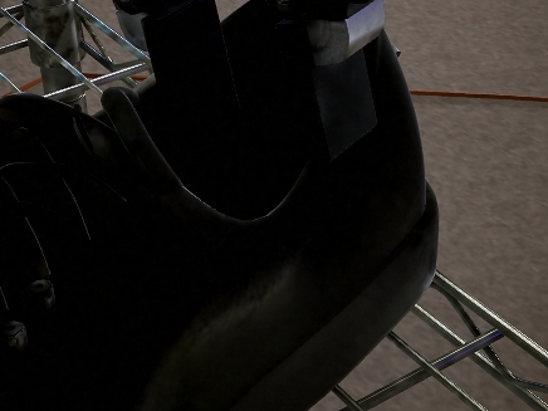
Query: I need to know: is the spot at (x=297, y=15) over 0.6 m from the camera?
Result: no
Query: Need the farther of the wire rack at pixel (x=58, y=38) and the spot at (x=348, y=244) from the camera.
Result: the wire rack at pixel (x=58, y=38)
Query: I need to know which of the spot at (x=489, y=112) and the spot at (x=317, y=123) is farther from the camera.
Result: the spot at (x=489, y=112)
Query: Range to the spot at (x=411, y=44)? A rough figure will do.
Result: 1.84 m
